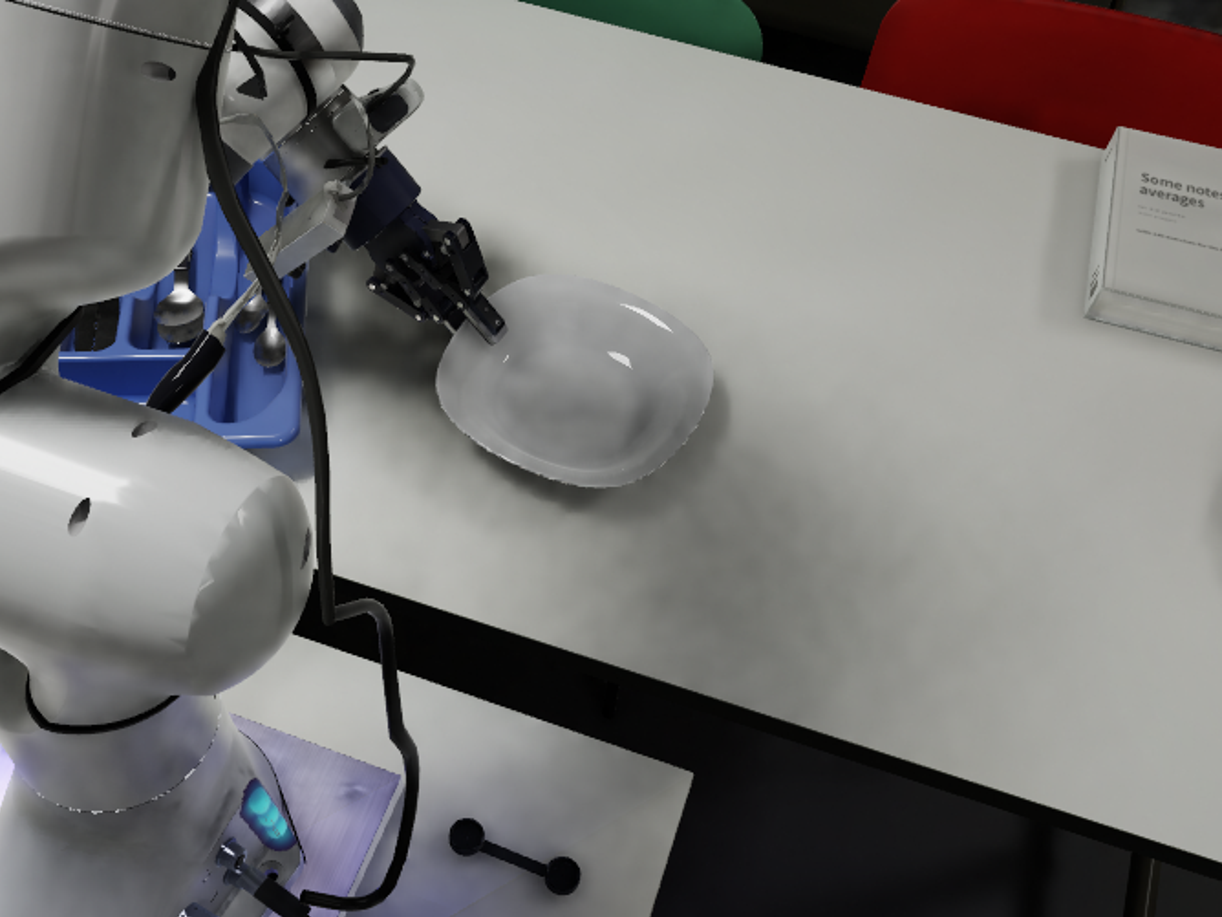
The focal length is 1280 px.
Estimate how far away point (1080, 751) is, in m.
0.910
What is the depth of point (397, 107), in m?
0.963
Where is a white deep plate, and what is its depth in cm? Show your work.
Position in the image: (538, 405)
Opposite edges: (463, 324), (689, 437)
Apparent size = sqrt((689 - 463)^2 + (437 - 324)^2) = 253 px
True size: about 21.2 cm
Depth = focal length * true size / apparent size = 1280 * 21.2 / 253 = 107.3 cm
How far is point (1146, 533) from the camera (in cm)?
102.4
